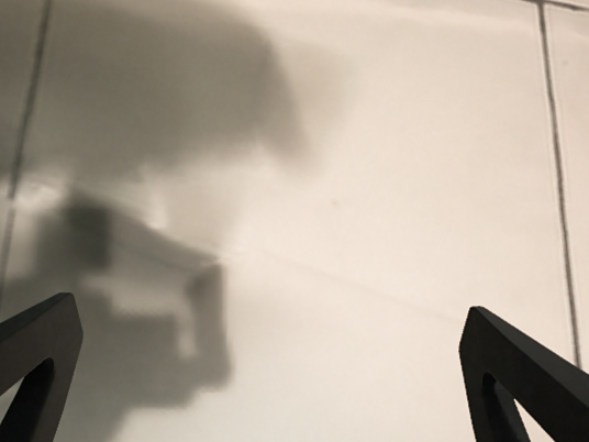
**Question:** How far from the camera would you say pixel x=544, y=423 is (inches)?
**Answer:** 3.3 in

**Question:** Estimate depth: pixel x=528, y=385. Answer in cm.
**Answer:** 8.9 cm

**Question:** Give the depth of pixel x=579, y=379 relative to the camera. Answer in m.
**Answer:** 0.081 m

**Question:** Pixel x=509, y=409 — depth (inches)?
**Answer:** 4.1 in

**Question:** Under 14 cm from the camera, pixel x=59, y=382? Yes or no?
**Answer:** yes

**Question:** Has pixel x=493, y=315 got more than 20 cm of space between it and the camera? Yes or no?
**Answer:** no

